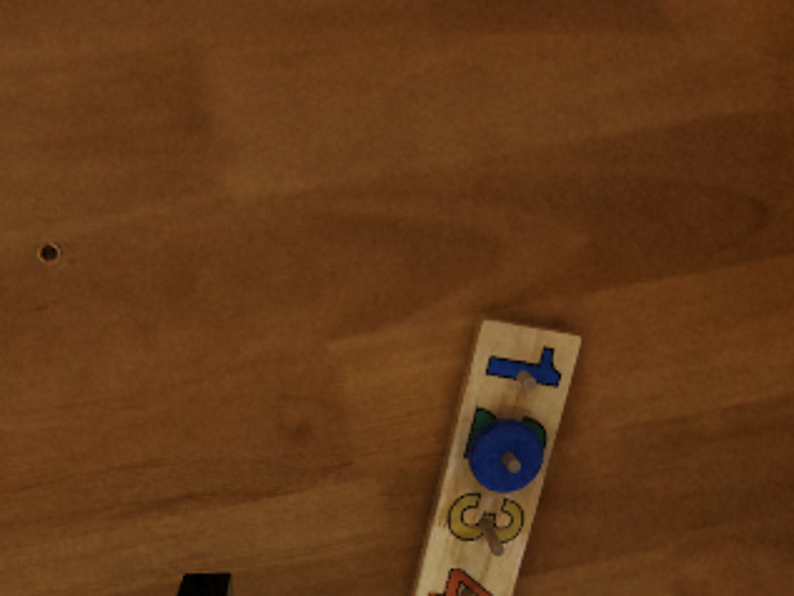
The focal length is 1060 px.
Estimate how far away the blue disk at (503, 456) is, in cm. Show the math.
Real span ≈ 3.9 cm
Opposite edges: (478, 482), (533, 428)
Span in the image = √((533 − 478)² + (482 − 428)²) = 77 px
Depth = focal length × real span / span in the image = 1060 × 3.9 / 77 = 53.7 cm
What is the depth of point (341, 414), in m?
0.54
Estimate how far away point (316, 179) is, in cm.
50.8
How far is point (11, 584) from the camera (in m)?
0.55
